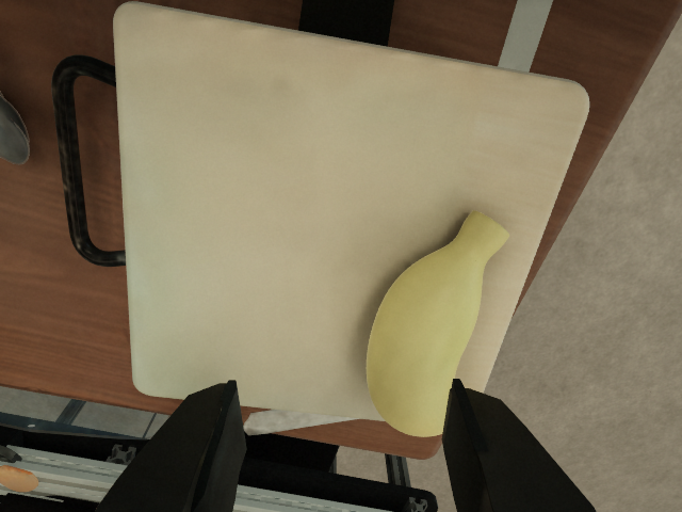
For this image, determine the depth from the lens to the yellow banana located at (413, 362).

approximately 13.9 centimeters

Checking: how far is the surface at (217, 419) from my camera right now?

approximately 9.3 centimeters

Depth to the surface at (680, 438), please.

approximately 132.7 centimeters

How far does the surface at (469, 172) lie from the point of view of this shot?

approximately 14.2 centimeters

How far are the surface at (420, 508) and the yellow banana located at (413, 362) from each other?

approximately 36.3 centimeters

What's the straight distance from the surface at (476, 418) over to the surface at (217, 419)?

approximately 5.7 centimeters

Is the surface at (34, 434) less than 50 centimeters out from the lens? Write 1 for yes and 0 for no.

1

